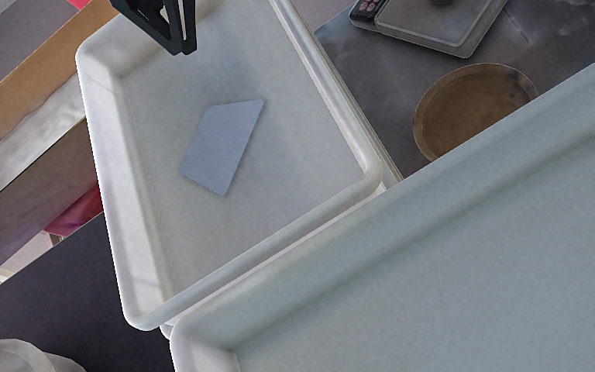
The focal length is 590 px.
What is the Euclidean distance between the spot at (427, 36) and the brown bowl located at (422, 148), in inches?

about 7.4 inches

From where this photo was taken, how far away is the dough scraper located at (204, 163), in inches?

about 28.6 inches

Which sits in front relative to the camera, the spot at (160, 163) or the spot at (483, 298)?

the spot at (483, 298)

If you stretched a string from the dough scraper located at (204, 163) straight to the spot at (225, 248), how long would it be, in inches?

about 4.8 inches

